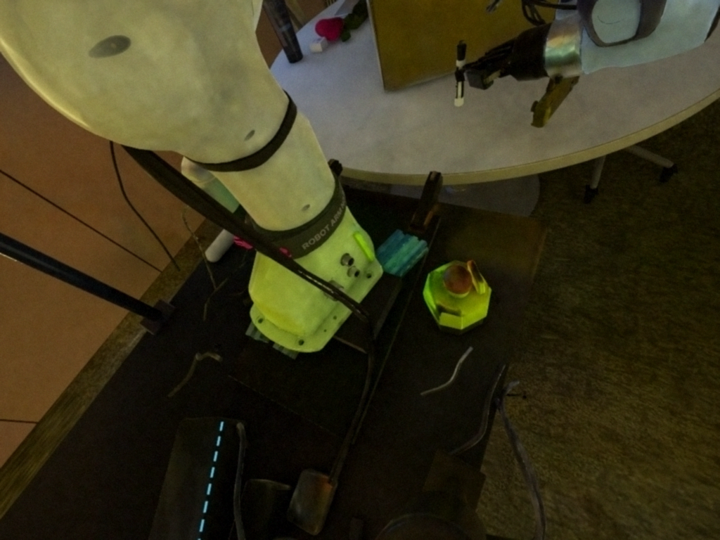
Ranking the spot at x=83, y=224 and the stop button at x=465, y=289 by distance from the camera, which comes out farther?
The spot at x=83, y=224
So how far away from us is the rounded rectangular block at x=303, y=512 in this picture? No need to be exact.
14 inches
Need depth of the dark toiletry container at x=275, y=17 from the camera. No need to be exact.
39 inches
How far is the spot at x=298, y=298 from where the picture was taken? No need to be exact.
15 inches
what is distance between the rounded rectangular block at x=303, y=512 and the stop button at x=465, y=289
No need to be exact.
13 inches
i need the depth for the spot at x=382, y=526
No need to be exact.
13 inches
